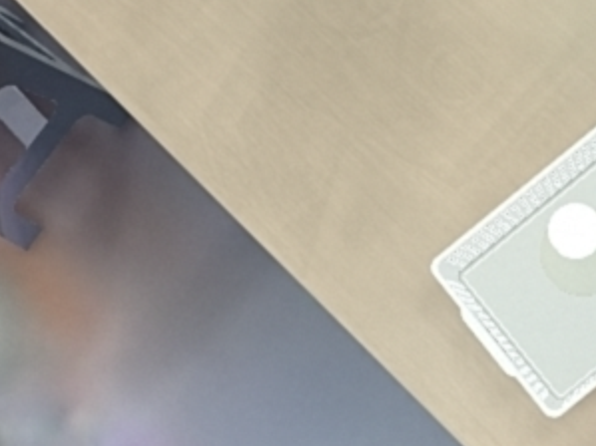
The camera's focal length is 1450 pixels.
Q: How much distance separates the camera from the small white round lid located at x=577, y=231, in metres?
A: 1.46 m
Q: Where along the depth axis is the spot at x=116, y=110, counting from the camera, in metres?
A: 2.51 m
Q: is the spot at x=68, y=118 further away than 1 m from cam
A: yes
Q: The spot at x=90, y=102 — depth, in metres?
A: 2.44 m
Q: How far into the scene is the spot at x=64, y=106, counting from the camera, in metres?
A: 2.39 m
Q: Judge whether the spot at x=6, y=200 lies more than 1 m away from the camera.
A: yes
